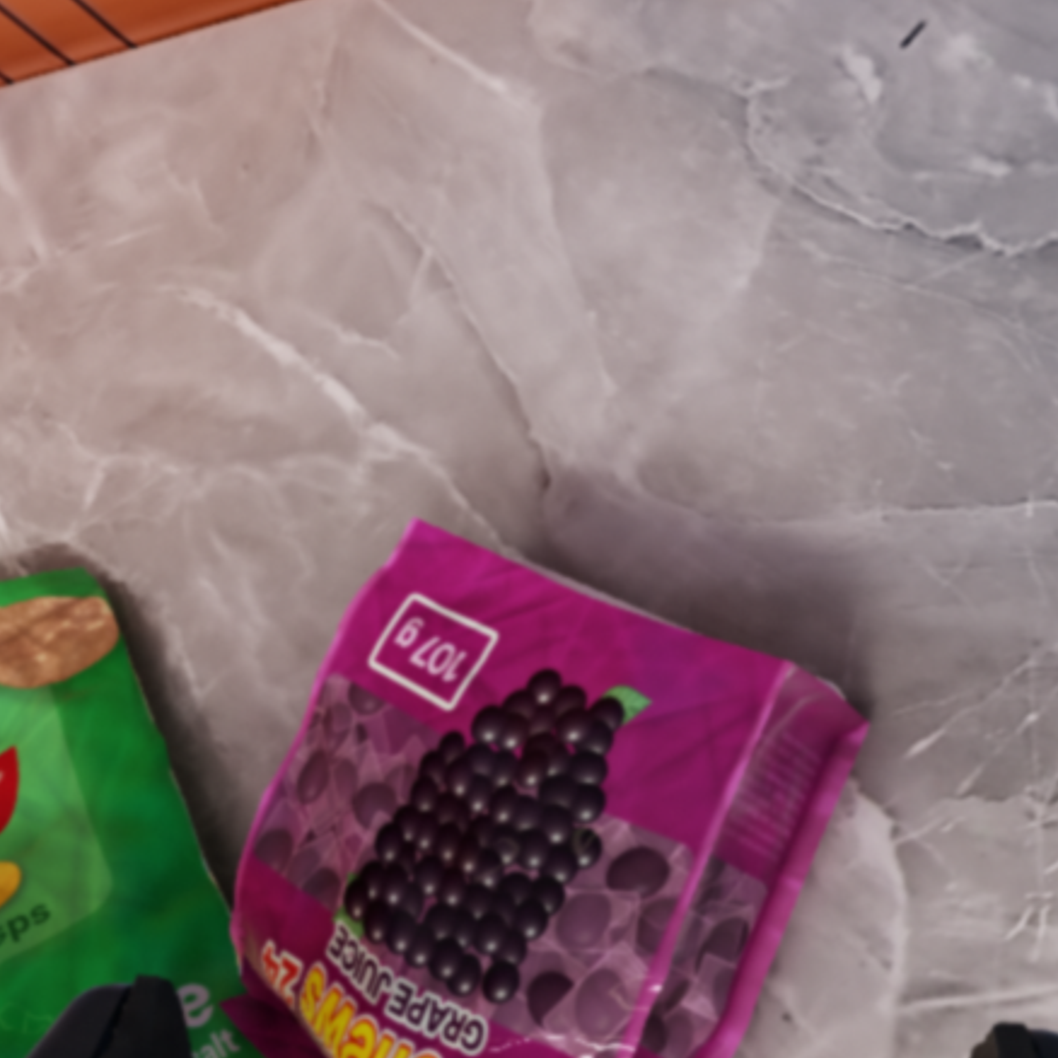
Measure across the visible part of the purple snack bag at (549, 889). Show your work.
Real size ≈ 13.7 cm
Edge pixels: (273, 777), (765, 977)
Apparent size = √((765 − 273)² + (977 − 777)²) = 531 px
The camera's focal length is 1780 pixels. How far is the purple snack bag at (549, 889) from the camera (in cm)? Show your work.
Distance = focal length × real size ÷ apparent size = 1780 × 13.7 ÷ 531 = 45.9 cm
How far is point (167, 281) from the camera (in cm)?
67.1
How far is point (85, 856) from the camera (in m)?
0.521
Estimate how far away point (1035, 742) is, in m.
0.440
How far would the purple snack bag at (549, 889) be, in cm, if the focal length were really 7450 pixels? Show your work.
Distance = focal length × real size ÷ apparent size = 7450 × 13.7 ÷ 531 = 192.2 cm
